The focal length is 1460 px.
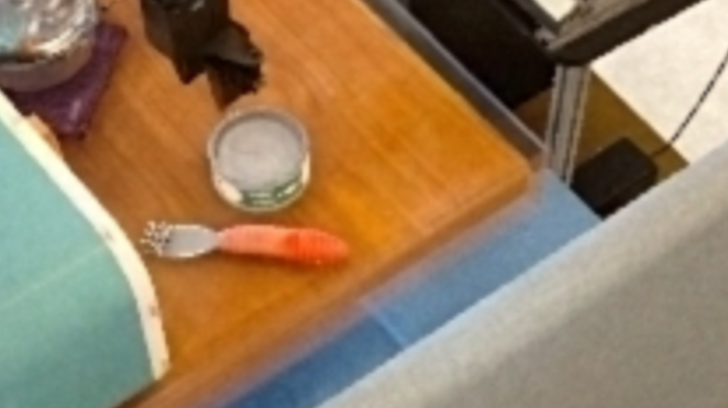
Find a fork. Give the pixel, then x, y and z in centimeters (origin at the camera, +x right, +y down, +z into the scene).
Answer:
(307, 240), at (-3.6, 2.4, 93.6)

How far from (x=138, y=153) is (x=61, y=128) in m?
0.06

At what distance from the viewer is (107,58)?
104.2 cm

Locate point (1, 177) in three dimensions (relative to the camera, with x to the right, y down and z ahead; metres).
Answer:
(-0.195, -0.014, 0.798)

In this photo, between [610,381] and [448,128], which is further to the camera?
[448,128]

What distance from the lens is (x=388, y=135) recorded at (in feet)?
3.32

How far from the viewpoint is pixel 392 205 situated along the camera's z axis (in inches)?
38.44

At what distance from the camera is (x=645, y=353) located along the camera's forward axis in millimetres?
916

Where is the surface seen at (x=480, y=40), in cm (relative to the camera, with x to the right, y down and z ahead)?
(12.3, -17.3, 155.2)

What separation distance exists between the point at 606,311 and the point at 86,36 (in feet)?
1.35

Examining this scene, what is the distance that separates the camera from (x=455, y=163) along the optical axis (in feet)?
3.27

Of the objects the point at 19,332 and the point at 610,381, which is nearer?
the point at 19,332

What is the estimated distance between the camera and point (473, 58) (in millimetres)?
1567

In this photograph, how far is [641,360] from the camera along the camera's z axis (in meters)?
0.92

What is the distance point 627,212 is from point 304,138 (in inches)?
9.35

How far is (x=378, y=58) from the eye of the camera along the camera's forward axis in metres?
1.06

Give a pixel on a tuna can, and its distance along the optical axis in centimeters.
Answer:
[272,177], 96.1 centimeters

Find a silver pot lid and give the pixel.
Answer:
[5,29]

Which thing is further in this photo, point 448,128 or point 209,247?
point 448,128

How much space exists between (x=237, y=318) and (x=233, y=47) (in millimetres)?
171
